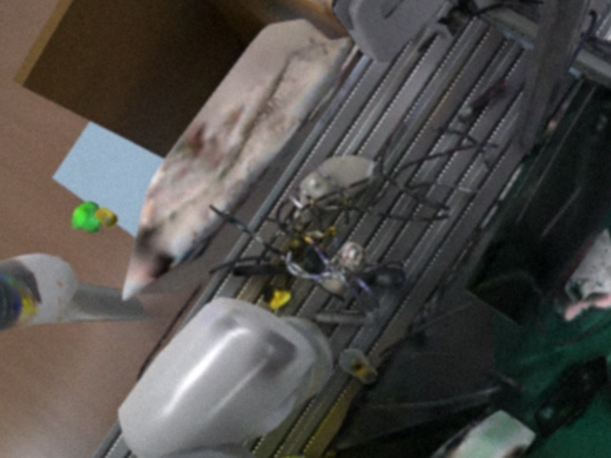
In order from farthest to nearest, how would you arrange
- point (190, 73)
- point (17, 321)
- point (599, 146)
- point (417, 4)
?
1. point (190, 73)
2. point (17, 321)
3. point (599, 146)
4. point (417, 4)

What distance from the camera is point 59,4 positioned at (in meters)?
1.26

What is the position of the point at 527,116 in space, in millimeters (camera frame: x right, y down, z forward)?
(271, -137, 932)

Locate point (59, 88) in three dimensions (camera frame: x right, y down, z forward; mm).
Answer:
(-419, -240, 1347)

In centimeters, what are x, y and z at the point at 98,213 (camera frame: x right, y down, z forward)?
(-29.9, -2.2, 113.5)

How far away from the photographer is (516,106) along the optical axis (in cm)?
109.4

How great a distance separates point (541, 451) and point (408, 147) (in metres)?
0.46

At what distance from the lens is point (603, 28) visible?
40.88 inches

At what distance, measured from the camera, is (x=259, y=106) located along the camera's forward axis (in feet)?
4.05

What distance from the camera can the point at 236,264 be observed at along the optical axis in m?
1.16

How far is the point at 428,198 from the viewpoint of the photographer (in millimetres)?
1077

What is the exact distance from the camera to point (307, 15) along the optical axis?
1302mm

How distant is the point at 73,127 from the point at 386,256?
118.3cm

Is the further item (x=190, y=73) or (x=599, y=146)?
(x=190, y=73)

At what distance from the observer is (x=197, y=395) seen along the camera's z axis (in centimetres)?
69.9

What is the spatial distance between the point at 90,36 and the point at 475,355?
0.84 m

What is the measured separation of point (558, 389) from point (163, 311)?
1.12 m

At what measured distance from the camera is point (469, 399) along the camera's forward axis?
1054mm

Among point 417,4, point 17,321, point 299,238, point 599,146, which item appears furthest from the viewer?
point 17,321

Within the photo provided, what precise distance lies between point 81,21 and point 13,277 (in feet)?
1.43

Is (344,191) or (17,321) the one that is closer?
(344,191)

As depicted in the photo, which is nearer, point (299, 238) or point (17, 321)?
point (299, 238)
